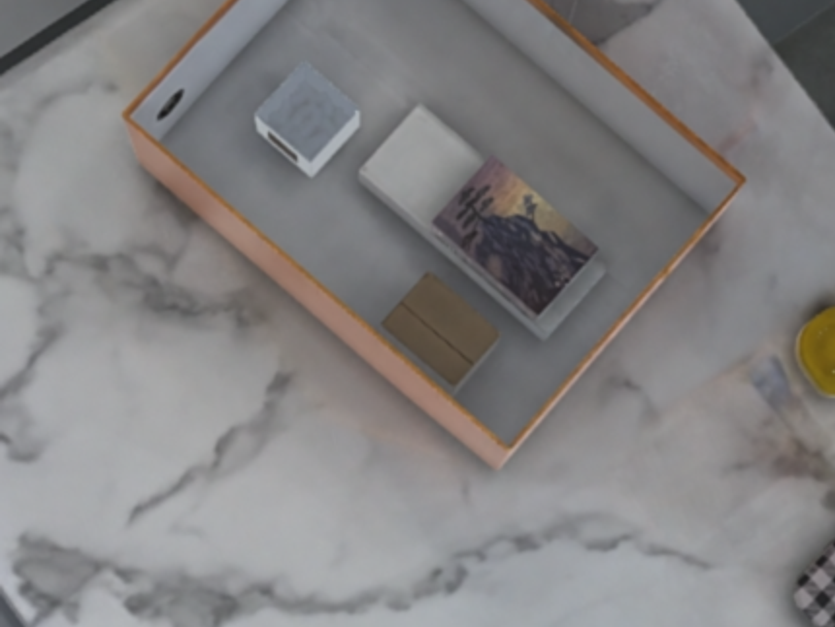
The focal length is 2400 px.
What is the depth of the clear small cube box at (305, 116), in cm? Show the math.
Actual size ≈ 5.2 cm
Edges: (276, 90), (339, 147)
Apparent size = √((339 - 276)² + (147 - 90)²) = 85 px
Distance from the camera = focal length · actual size / apparent size = 2400 · 5.2 / 85 = 146.8 cm
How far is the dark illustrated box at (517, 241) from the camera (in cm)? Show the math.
Actual size ≈ 8.3 cm
Edges: (459, 190), (567, 285)
Apparent size = √((567 - 459)² + (285 - 190)²) = 144 px
Distance from the camera = focal length · actual size / apparent size = 2400 · 8.3 / 144 = 138.3 cm
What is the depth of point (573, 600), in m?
1.401
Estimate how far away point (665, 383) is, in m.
1.429
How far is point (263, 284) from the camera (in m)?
1.413
